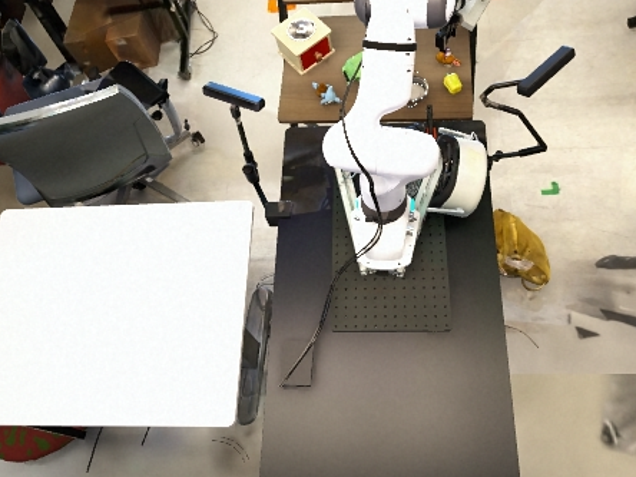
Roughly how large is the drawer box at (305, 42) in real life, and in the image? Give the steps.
True size ≈ 18.1 cm
Opposite edges: (287, 18), (319, 62)
Apparent size = √((319 − 287)² + (62 − 18)²) = 54 px
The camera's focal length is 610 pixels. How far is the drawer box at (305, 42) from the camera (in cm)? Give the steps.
Distance = focal length × true size ÷ apparent size = 610 × 18.1 ÷ 54 = 204.5 cm
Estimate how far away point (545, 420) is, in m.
2.116
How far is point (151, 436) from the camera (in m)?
2.256
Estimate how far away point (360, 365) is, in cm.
152.9
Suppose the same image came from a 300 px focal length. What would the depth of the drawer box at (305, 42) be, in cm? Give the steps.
Distance = focal length × true size ÷ apparent size = 300 × 18.1 ÷ 54 = 100.6 cm
